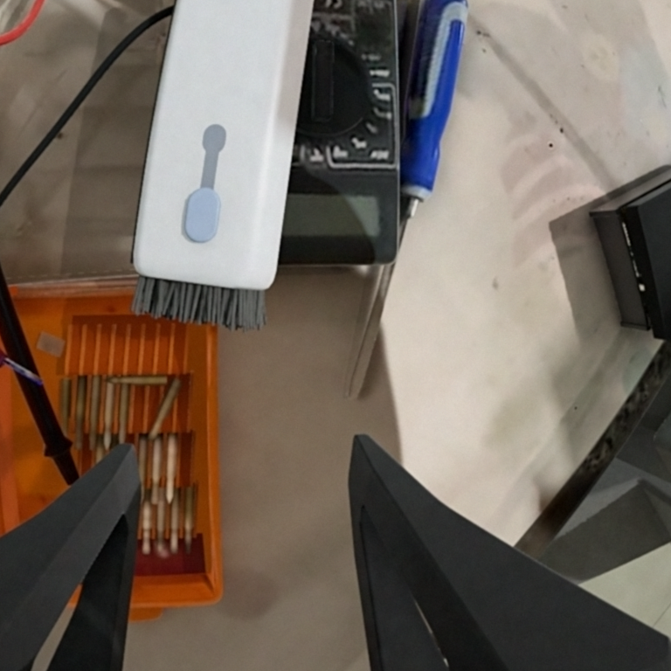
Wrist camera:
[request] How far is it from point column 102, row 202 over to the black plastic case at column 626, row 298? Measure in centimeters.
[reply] ~23.2cm
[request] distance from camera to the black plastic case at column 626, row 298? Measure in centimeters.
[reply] It's roughly 24.1cm from the lens.
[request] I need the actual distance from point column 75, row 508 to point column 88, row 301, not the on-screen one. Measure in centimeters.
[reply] Close to 12.7cm.
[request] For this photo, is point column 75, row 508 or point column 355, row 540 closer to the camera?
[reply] That's point column 75, row 508.
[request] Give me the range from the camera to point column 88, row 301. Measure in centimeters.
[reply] About 18.7cm from the camera.
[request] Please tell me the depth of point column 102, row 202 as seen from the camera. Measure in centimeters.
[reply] Roughly 18.4cm from the viewpoint.
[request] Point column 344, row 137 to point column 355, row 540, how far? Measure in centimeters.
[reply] The distance is about 13.3cm.
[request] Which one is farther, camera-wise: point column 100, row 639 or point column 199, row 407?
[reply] Point column 199, row 407.
